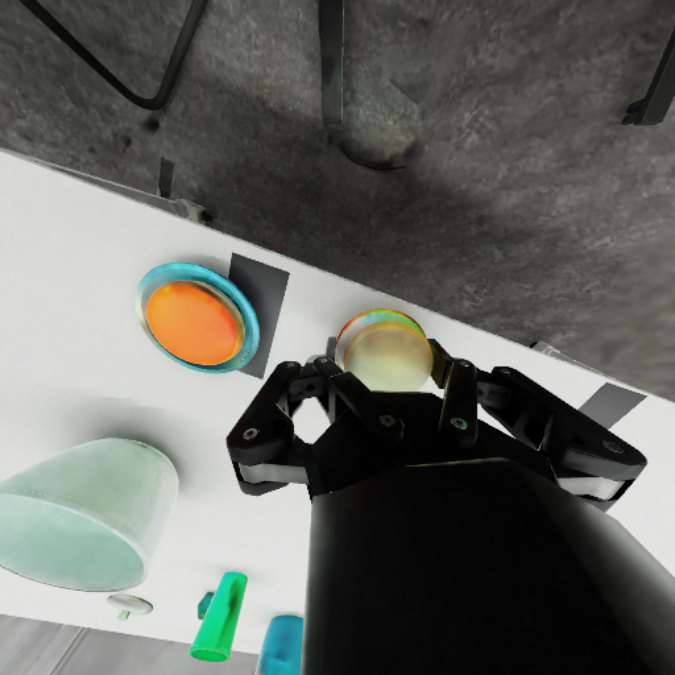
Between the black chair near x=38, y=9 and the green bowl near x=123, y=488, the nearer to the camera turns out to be the green bowl.
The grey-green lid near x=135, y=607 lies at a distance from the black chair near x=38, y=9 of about 123 centimeters.
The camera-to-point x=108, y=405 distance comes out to 23 centimeters.
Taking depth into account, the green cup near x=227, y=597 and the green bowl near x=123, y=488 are 32 centimeters apart.
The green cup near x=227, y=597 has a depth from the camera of 34 centimeters.
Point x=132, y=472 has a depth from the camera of 21 centimeters.
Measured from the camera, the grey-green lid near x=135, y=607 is 42 centimeters away.
